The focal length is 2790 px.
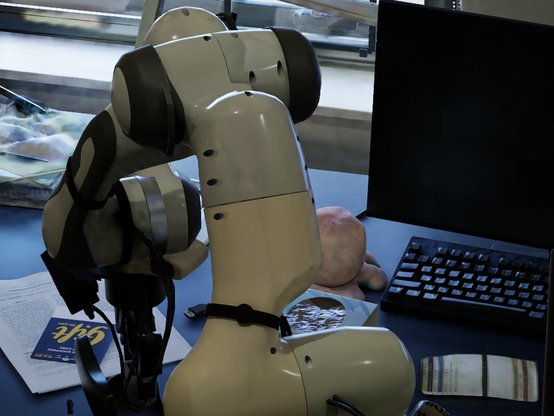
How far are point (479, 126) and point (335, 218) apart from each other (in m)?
0.234

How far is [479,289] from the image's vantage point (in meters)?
3.678

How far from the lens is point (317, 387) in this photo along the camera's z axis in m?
2.735

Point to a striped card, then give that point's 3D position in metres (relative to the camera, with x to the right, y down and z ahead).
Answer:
(461, 381), at (0.234, 0.220, 3.532)

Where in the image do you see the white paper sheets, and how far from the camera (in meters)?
(17, 312), 3.685 meters

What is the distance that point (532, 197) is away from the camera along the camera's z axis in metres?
3.635

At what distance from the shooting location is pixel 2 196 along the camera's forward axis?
155.28 inches

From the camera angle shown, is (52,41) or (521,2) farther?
(52,41)

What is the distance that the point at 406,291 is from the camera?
3.689 meters

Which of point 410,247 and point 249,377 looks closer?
point 249,377

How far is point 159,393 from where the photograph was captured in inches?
136.86

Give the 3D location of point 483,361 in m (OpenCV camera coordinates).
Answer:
(0.264, 0.196, 3.575)

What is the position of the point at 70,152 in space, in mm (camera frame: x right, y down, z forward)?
(-294, -80, 3978)

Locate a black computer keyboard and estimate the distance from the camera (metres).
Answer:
[458, 270], 3.717 metres

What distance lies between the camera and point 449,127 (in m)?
3.633

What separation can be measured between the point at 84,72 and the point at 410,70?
759 mm

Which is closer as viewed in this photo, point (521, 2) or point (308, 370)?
point (308, 370)

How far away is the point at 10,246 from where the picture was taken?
151.45 inches

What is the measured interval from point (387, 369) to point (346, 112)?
4.536 feet

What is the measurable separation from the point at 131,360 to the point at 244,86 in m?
0.719
